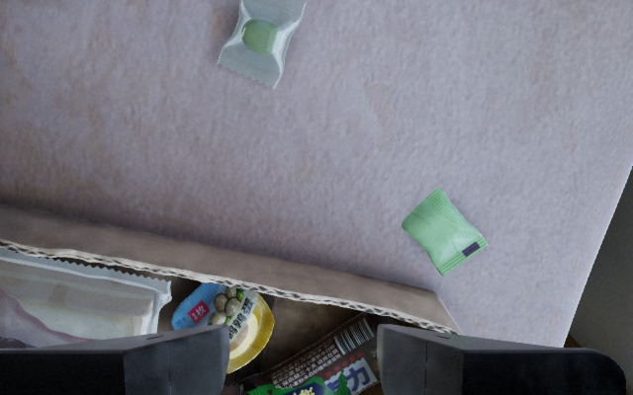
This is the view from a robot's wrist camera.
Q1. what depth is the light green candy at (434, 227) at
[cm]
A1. Estimated at 27.9 centimetres.

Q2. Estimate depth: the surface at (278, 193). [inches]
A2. Roughly 10.8 inches from the viewpoint.

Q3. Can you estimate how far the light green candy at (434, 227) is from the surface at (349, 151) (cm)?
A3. That's roughly 5.6 centimetres.

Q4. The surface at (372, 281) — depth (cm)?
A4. About 27.6 centimetres.

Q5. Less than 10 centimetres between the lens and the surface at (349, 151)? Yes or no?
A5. No.

